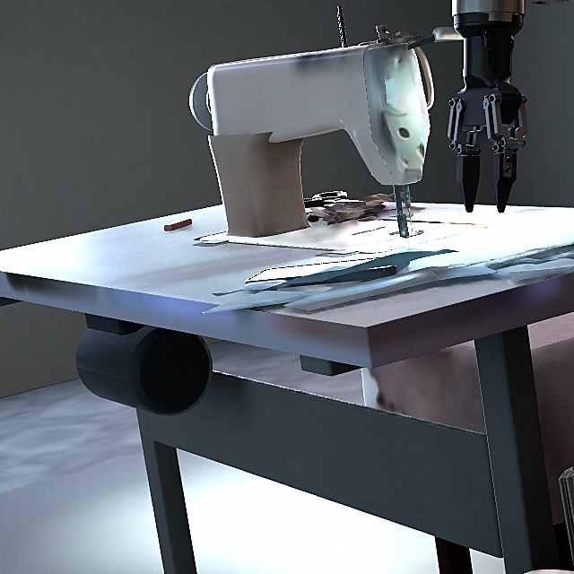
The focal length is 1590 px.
Q: How far off is the pale cloth at (x=356, y=290) from whoever took this picture in m? Format: JSON
A: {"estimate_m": 1.57}
Q: Is the point at (x=406, y=303) farther from the camera than the white sewing machine at (x=378, y=75), or is it the other way around? Format: JSON
A: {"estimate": "white sewing machine at (x=378, y=75)"}
Q: Judging from the image, how far is the point at (x=473, y=2) from the pale cloth at (x=356, y=290) in m? Format: JSON
A: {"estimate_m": 0.31}
Q: Hey, which is nearer the camera, the point at (x=164, y=233) or the point at (x=473, y=2)? Format: JSON
A: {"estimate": "point at (x=473, y=2)"}
Q: How far away from the viewer does the point at (x=495, y=347) sit in m? Format: JSON
A: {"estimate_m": 1.66}
Q: Find the depth of the point at (x=272, y=552). Measure in m. Format: JSON
A: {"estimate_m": 3.07}
Q: Is it more than 0.92m from the camera to the point at (x=162, y=399)? Format: JSON
A: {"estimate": true}
Q: What's the spatial distance between the point at (x=495, y=347) and the white sewing machine at (x=378, y=75) in m? Format: JSON
A: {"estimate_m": 0.39}
